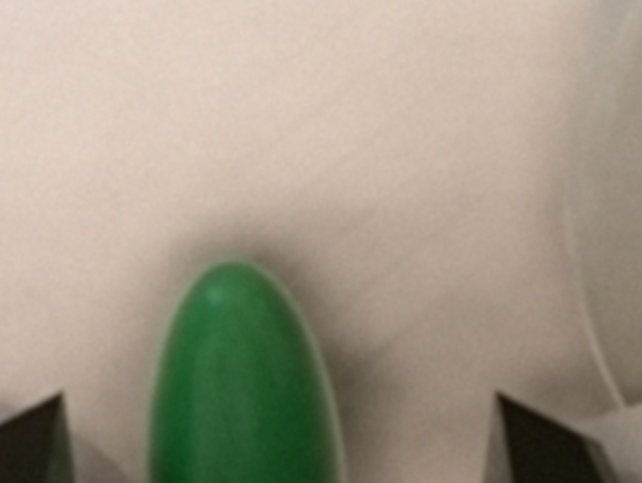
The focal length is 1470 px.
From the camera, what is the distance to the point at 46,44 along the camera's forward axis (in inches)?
5.02

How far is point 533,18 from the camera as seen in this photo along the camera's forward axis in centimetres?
12.4

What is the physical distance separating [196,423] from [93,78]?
0.032m

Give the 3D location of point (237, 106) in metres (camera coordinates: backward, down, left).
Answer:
(-0.131, -0.012, 0.007)

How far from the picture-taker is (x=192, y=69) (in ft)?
0.423

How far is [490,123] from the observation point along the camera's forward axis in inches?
5.17

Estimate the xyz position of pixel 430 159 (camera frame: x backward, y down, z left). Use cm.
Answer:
(-13.4, -0.7, -1.0)

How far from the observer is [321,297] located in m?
0.146

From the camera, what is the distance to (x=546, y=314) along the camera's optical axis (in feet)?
0.479

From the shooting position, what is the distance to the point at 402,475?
16.2 cm

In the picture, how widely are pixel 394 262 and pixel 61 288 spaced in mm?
33

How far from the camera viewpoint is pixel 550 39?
12.5 centimetres

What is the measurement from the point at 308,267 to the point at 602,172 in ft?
0.104

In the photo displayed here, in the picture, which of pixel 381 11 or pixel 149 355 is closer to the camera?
pixel 381 11

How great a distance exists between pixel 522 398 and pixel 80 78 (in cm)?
5.7

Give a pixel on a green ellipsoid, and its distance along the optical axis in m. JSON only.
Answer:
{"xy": [239, 338], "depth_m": 0.130}
